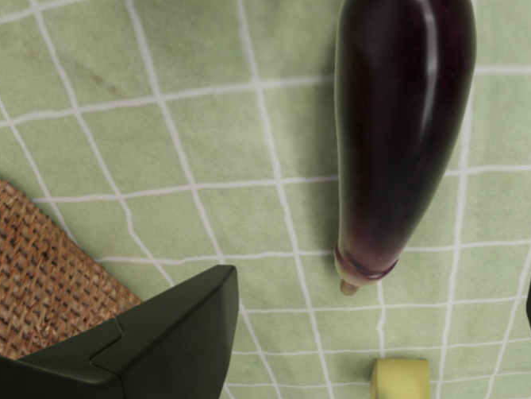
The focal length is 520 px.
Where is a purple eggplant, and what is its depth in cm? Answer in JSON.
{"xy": [408, 138], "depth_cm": 14.6}
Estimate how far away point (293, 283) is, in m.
0.27
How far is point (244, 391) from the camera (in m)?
0.36
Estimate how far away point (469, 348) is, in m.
0.31
